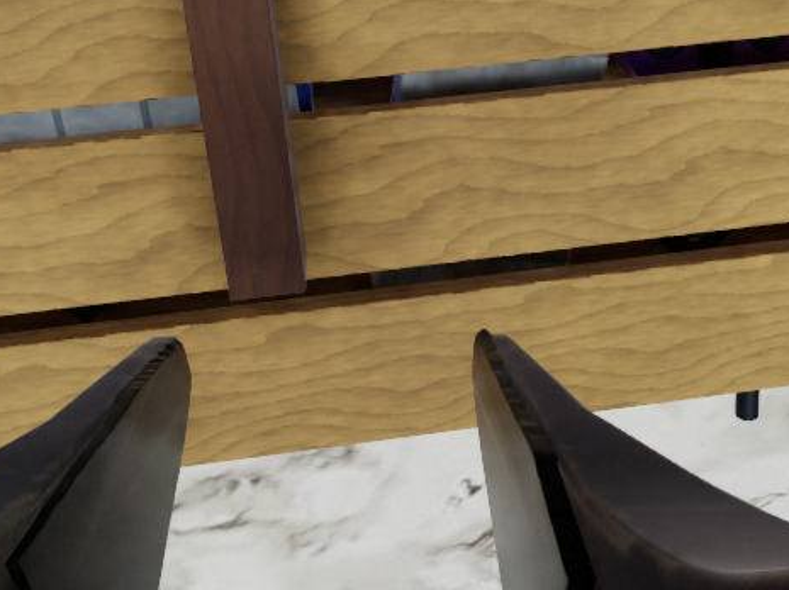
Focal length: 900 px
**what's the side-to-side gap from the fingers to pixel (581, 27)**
2.2 inches to the right to line up with pixel (581, 27).

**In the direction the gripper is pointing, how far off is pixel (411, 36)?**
Still 3.0 inches.

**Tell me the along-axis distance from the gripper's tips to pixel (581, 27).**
Pixel (581, 27) is 3.1 inches ahead.

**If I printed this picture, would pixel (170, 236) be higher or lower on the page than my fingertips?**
In the picture, pixel (170, 236) appears higher than the fingertips.

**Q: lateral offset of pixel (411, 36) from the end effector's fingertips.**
It comes to 0.7 inches to the right.

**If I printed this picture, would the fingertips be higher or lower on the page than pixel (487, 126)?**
The fingertips are lower in the picture.

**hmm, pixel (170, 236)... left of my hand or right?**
Hmm, left.

